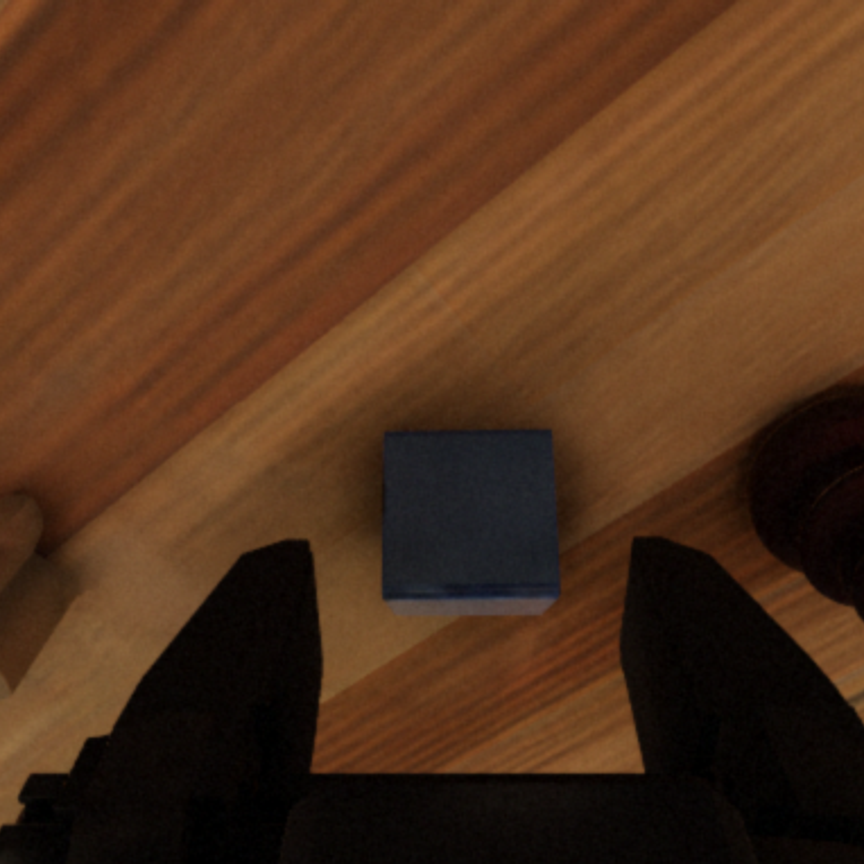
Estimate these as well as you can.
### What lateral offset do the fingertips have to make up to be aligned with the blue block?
left 0.2 in

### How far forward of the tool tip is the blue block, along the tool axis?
0.6 in

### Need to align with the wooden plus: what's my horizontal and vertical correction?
left 3.1 in, then down 0.4 in

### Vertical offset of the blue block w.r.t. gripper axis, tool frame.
up 0.4 in

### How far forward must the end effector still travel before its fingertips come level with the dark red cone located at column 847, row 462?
0.3 in

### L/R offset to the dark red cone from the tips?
right 2.3 in

